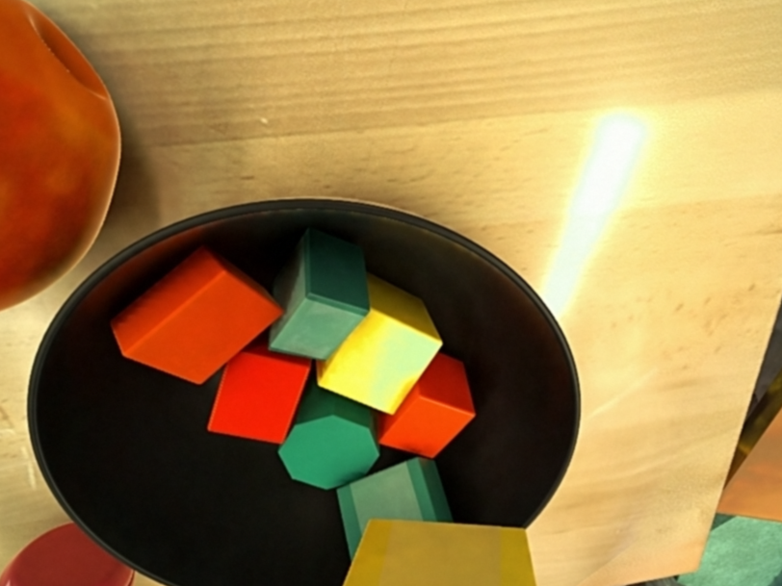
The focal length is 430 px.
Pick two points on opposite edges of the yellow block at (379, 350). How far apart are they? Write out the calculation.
Actual size: about 4.9 cm
Opposite edges: (352, 399), (411, 294)
Size in the image = sqrt((411 - 352)^2 + (399 - 294)^2) = 120 px
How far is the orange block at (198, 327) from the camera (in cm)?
13.0
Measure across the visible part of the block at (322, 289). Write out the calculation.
Actual size: about 4.5 cm
Opposite edges: (309, 357), (333, 236)
Size in the image = sqrt((333 - 309)^2 + (357 - 236)^2) = 123 px
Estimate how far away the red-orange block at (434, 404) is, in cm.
18.0
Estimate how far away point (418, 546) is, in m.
0.101
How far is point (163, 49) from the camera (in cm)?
14.2
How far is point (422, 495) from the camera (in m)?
0.169
